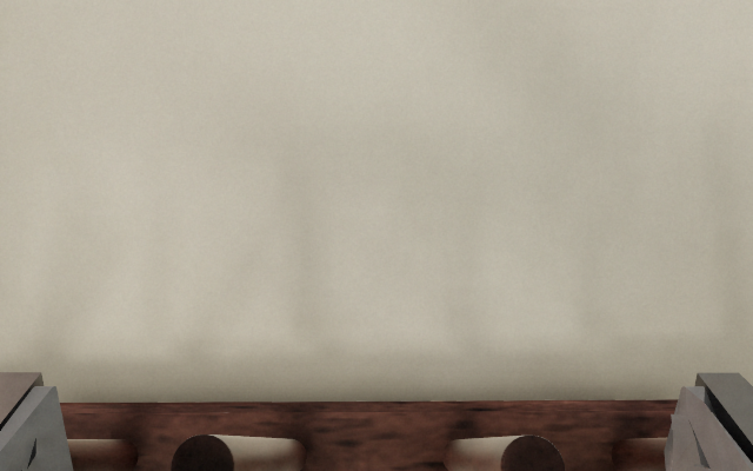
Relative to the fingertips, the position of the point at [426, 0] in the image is higher.
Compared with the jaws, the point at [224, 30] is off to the left.
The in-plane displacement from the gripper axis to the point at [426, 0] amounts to 1.6 centimetres to the right and 3.6 centimetres up.
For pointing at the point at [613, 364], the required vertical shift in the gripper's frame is down.
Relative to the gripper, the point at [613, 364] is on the right.
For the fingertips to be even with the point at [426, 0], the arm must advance 16.0 centimetres.
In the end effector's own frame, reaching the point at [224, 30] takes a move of 4.4 centimetres to the left, 2.8 centimetres up and 15.4 centimetres forward.
